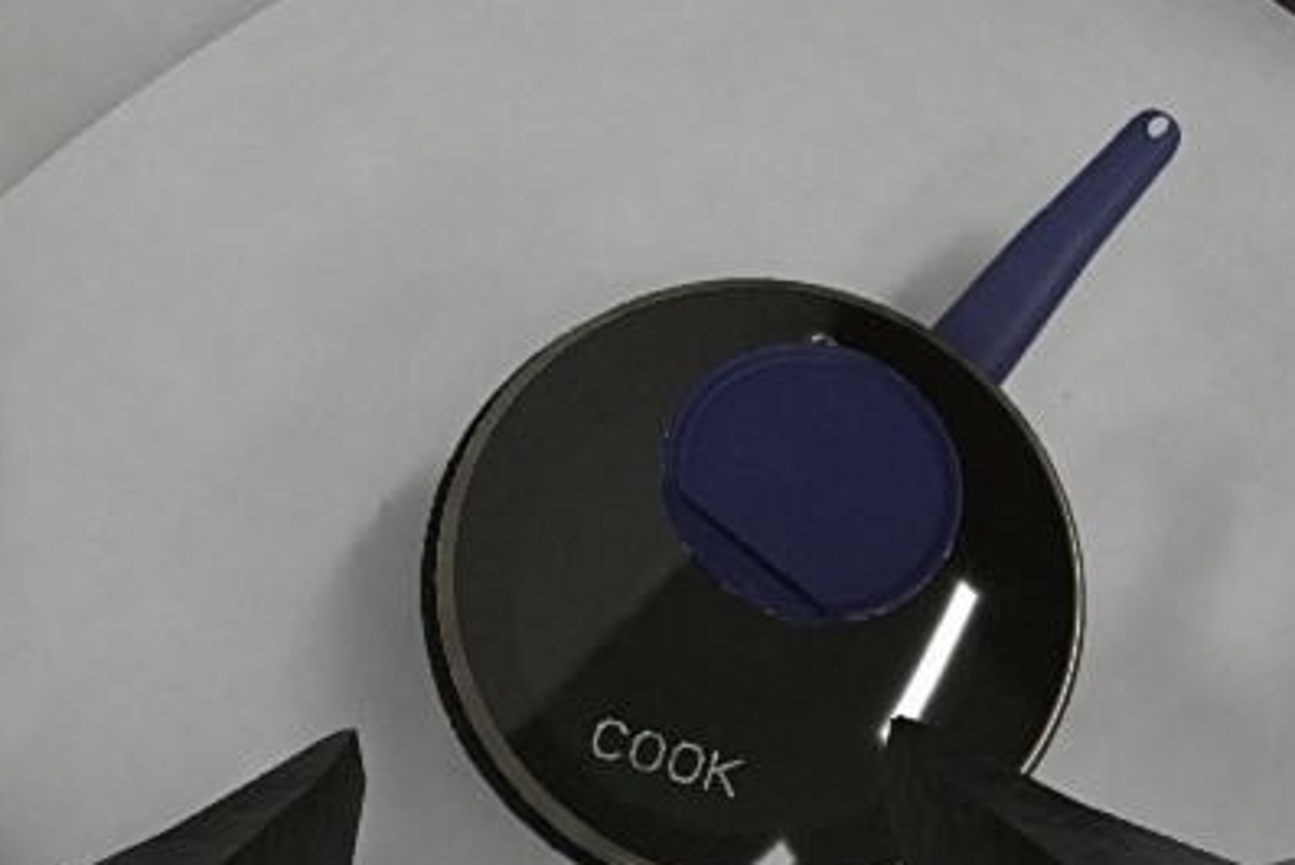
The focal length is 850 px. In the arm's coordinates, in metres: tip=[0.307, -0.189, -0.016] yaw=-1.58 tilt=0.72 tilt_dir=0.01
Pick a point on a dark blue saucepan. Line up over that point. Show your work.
Dark blue saucepan: at (1081, 210)
Spot straight below the gripper: (624, 791)
Error right in the picture ≈ 0.154 m
Error up in the picture ≈ 0.158 m
Picture right, in the arm's axes = (cos(yaw), sin(yaw)) = (cos(-1.58), sin(-1.58)) = (-0.009, -1.000)
Picture up, in the arm's axes = (-sin(yaw), cos(yaw)) = (1.000, -0.009)
Move = error right × picture right + error up × picture up = 0.154 × (-0.009, -1.000) + 0.158 × (1.000, -0.009) = (0.157, -0.155) m
Target = tip + move = (0.307, -0.189) + (0.157, -0.155) = (0.464, -0.344) m
Length of the move = √(0.157² + (-0.155)²) = 0.221 m
Already lined up (within 0.02 m)? 0.221 ≥ 0.02, so no
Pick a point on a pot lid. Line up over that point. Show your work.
Pot lid: at (689, 530)
Spot straight below the gripper: (624, 791)
Error right in the picture ≈ 0.015 m
Error up in the picture ≈ 0.044 m
Picture right, in the arm's axes = (cos(yaw), sin(yaw)) = (cos(-1.58), sin(-1.58)) = (-0.009, -1.000)
Picture up, in the arm's axes = (-sin(yaw), cos(yaw)) = (1.000, -0.009)
Move = error right × picture right + error up × picture up = 0.015 × (-0.009, -1.000) + 0.044 × (1.000, -0.009) = (0.044, -0.015) m
Target = tip + move = (0.307, -0.189) + (0.044, -0.015) = (0.351, -0.204) m
Length of the move = √(0.044² + (-0.015)²) = 0.046 m
Already lined up (within 0.02 m)? 0.046 ≥ 0.02, so no
